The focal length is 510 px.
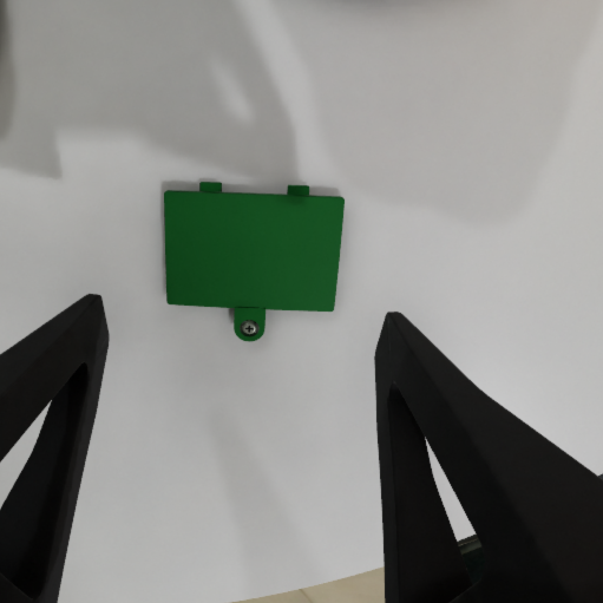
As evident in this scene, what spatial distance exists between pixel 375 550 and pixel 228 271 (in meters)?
0.140

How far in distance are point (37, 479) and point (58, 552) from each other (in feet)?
0.050

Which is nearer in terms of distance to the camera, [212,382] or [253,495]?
[212,382]

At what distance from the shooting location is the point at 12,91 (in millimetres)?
111

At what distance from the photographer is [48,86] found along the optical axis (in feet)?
0.367

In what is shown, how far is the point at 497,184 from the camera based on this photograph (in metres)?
0.132

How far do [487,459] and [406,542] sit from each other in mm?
38

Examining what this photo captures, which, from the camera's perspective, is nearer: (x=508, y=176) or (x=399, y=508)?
(x=399, y=508)

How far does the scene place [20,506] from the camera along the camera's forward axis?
3.23 inches

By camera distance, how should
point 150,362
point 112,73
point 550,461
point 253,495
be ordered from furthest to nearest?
point 253,495 > point 150,362 > point 112,73 > point 550,461

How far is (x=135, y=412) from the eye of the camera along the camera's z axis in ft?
0.521

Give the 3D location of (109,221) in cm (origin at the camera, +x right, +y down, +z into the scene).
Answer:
(-5.2, -2.1, 13.0)

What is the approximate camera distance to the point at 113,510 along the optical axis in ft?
0.594

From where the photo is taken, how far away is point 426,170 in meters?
0.129

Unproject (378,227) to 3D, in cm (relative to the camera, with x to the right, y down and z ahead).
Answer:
(2.1, -1.9, 13.5)

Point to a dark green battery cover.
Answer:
[283, 238]

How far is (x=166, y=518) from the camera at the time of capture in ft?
0.601

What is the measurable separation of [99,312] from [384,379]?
6.0 cm
